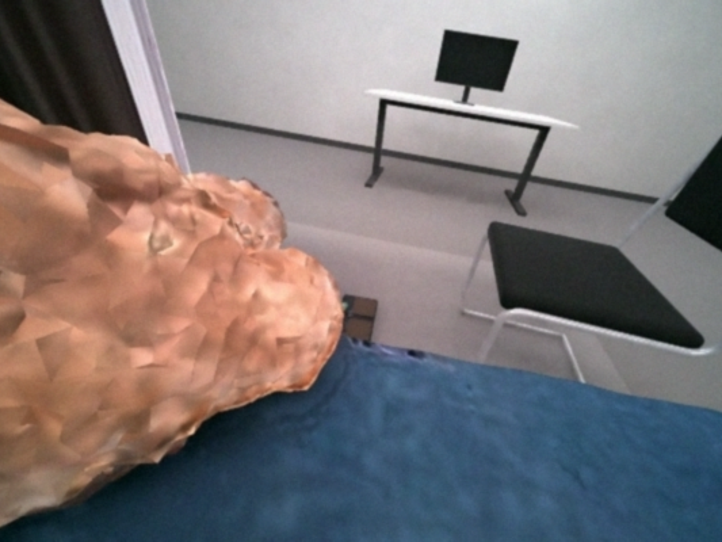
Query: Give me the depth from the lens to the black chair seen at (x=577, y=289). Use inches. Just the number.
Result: 26.1
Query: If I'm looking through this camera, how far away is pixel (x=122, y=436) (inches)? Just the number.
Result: 3.1
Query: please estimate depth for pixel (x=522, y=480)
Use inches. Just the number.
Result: 4.8
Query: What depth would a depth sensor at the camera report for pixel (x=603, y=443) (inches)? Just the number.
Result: 5.3
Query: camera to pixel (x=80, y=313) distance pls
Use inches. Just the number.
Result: 2.6
